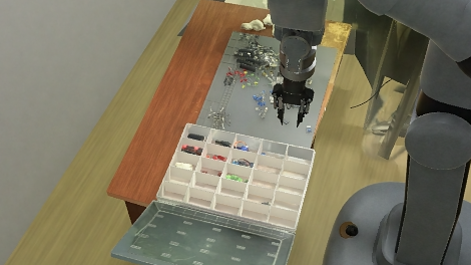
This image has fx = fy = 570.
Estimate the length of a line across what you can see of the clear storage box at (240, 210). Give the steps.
Physical size ≈ 33.2 cm
Edges: (159, 189), (297, 225)
Apparent size = sqrt((297 - 159)^2 + (225 - 189)^2) = 143 px
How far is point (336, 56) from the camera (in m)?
1.608
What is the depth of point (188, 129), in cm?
144.5
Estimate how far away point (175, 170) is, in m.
1.365
